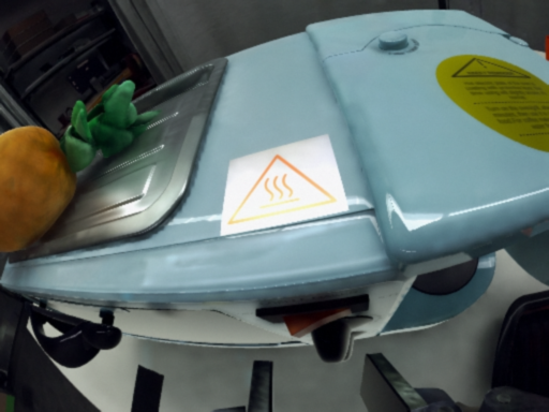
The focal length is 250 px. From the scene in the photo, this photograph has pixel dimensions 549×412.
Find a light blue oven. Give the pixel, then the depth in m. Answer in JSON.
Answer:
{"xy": [309, 196], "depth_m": 0.065}

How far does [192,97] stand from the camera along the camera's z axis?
158 mm

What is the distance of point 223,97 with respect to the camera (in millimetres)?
121

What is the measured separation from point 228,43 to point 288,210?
42.63 inches

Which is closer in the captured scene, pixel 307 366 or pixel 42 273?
pixel 42 273

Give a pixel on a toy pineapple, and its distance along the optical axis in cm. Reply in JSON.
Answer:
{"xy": [31, 176], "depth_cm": 9.8}

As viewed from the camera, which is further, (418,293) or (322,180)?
(418,293)

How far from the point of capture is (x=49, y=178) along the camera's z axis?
111mm

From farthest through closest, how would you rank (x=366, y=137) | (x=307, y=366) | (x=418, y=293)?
(x=307, y=366), (x=418, y=293), (x=366, y=137)

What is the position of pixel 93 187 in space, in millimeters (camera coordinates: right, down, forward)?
(-123, -13, 139)

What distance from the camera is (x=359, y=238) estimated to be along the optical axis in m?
0.06

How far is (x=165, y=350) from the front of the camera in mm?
257

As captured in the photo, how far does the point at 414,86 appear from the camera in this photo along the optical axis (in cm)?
7.1

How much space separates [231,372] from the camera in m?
0.22

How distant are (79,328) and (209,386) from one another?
194 mm

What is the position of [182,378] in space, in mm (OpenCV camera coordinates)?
(-107, 201, 229)

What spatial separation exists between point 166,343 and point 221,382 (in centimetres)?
9.2

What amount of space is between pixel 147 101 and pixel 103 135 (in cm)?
5.7

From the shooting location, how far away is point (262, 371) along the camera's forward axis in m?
0.07
